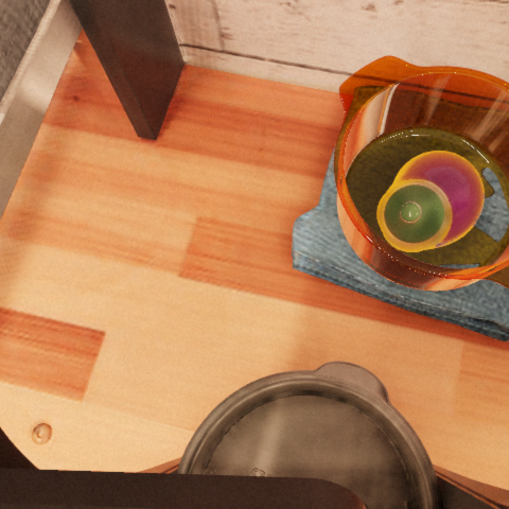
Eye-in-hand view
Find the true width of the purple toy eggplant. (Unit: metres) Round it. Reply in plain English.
Best guess: 0.03 meters.
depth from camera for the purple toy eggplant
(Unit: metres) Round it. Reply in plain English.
0.16 meters or so.
